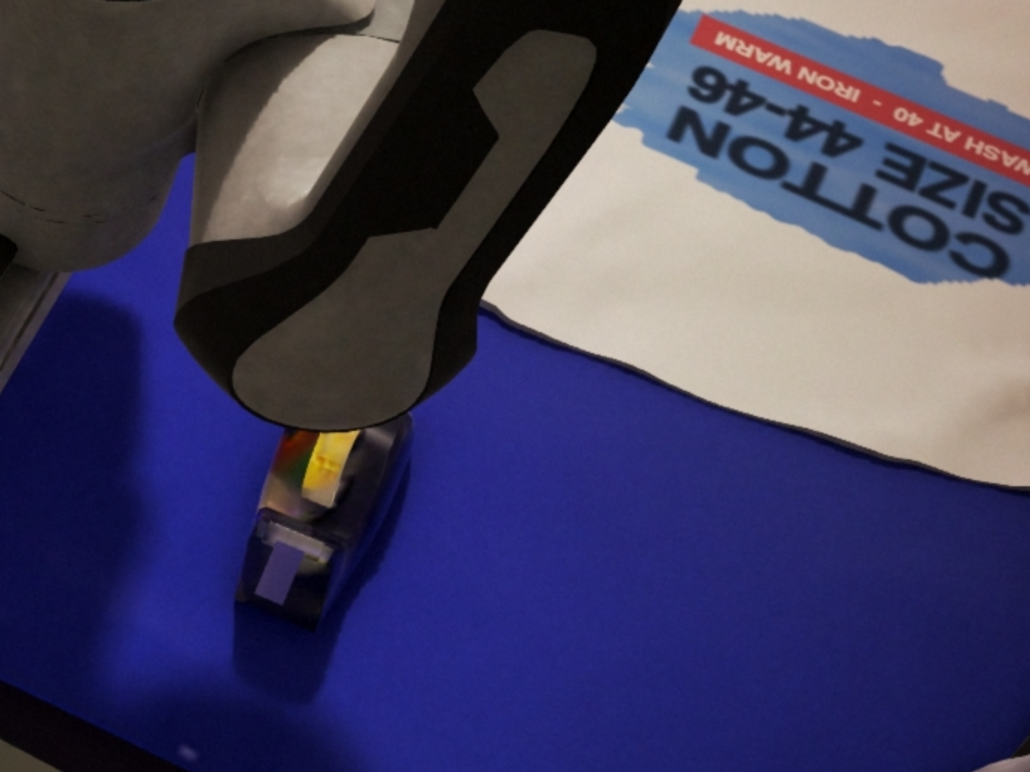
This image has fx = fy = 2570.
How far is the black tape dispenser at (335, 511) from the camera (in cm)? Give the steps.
Real size ~ 5.1 cm
Endpoints: (264, 483), (378, 528)
Apparent size = sqrt((378 - 264)**2 + (528 - 483)**2) = 123 px
Distance = focal length * real size / apparent size = 2570 * 5.1 / 123 = 106.6 cm
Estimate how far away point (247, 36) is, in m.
0.85
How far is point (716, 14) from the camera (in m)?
1.21
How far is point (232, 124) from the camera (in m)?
0.85
